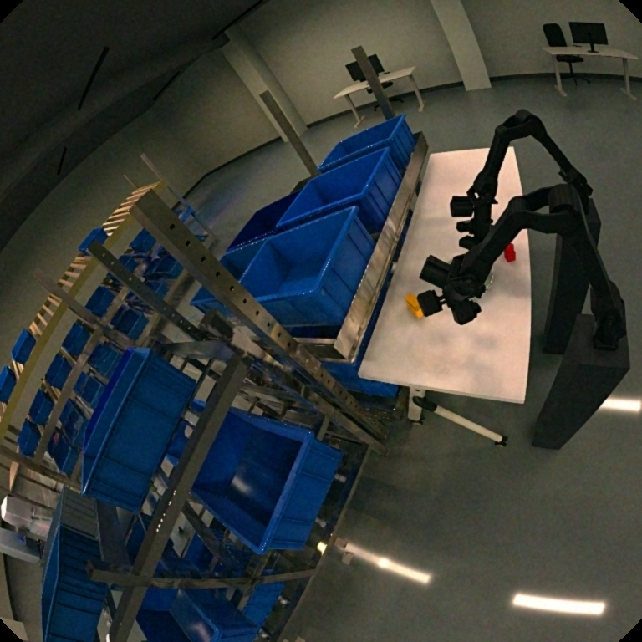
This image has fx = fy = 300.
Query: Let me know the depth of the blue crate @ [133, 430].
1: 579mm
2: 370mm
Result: 1
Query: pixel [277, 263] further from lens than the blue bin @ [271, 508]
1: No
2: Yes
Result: 2
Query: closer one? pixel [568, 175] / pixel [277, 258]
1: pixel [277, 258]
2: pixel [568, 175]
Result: 2
